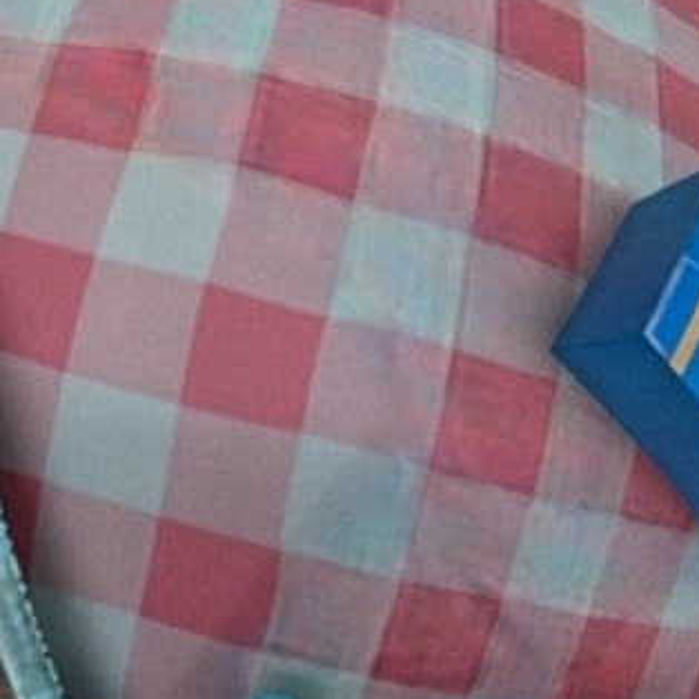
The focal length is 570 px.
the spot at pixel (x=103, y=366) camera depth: 0.128 meters
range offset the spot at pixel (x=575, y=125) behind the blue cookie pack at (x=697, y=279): 0.050 meters
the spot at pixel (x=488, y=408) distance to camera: 0.143 meters
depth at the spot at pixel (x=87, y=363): 0.128 meters
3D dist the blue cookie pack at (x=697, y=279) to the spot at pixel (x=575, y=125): 0.071 meters
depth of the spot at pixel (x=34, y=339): 0.126 meters
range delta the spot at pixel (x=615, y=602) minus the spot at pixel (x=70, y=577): 0.024 meters
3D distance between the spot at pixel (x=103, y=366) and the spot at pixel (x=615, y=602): 0.156 meters
